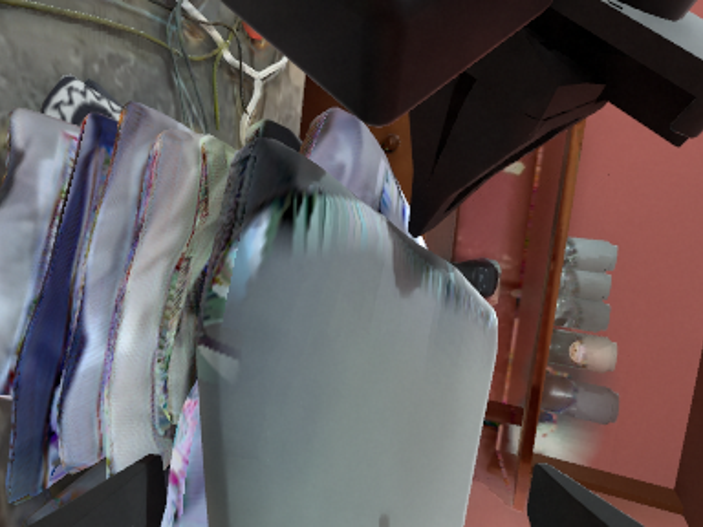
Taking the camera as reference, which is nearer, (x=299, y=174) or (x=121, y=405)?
(x=299, y=174)

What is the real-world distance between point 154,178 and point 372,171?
0.332 ft

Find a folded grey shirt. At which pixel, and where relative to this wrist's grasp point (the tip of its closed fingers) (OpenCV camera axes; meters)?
[348,335], offset (0.001, -0.033, 0.001)

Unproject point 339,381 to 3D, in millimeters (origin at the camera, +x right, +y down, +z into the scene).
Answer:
(-3, 27, 107)

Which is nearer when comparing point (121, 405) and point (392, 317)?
point (392, 317)

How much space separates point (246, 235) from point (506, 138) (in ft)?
0.250

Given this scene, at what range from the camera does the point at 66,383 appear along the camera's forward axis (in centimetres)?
18.9

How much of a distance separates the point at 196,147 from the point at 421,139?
114mm

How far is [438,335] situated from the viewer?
0.570 ft

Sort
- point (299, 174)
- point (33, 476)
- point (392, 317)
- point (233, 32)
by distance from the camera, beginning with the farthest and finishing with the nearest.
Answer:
point (233, 32)
point (33, 476)
point (392, 317)
point (299, 174)

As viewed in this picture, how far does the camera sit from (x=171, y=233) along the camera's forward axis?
21.1cm

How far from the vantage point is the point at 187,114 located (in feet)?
1.284

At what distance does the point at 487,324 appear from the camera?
0.262 meters

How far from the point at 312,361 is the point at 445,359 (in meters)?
0.099

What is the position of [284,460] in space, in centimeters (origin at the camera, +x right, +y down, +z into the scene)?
(-1.3, 3.7, 9.0)

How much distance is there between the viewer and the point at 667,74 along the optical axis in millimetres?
100

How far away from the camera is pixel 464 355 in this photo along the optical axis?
211 mm

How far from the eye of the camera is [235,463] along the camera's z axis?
87mm
